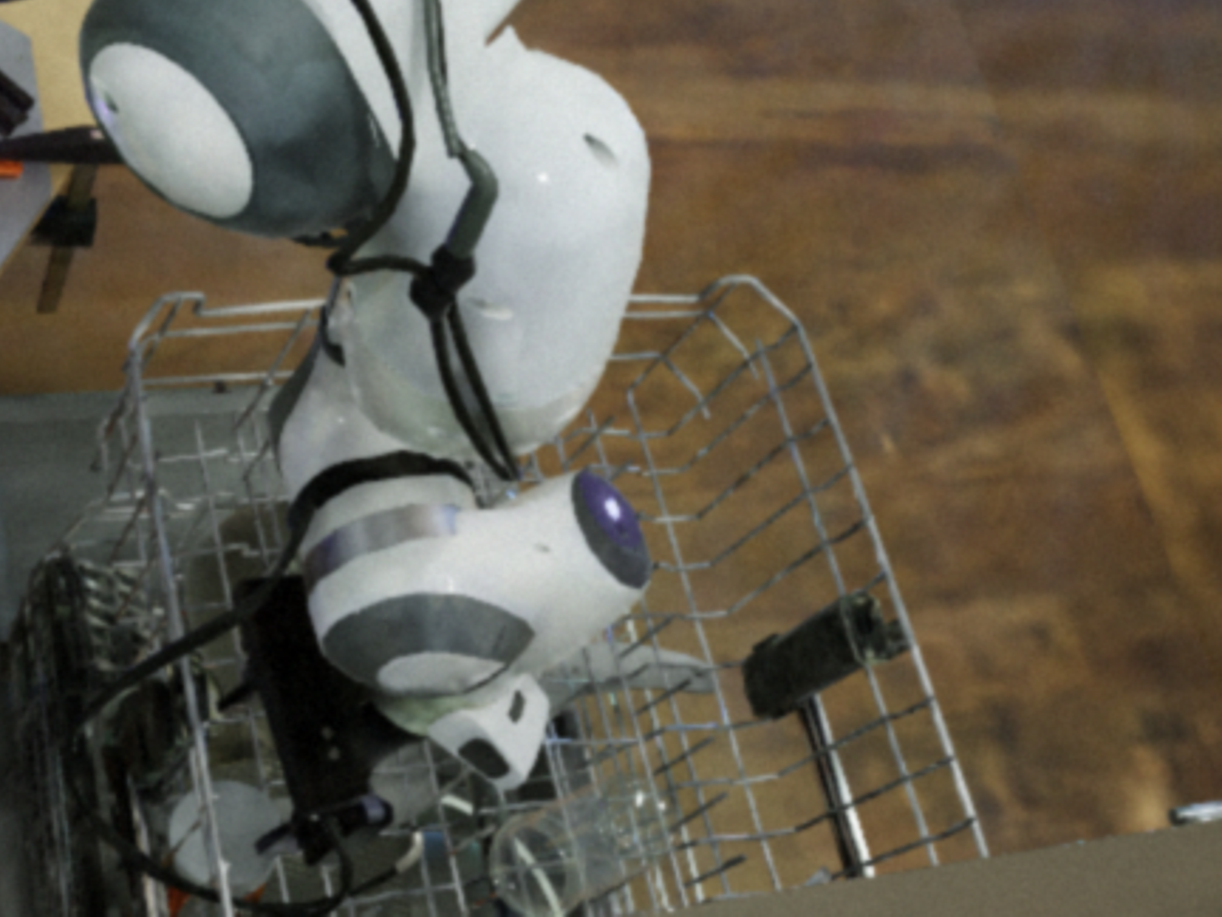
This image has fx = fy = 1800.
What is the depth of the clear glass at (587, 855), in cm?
110.8
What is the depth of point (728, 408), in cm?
224.1
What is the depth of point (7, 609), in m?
1.61
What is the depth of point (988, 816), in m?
2.10
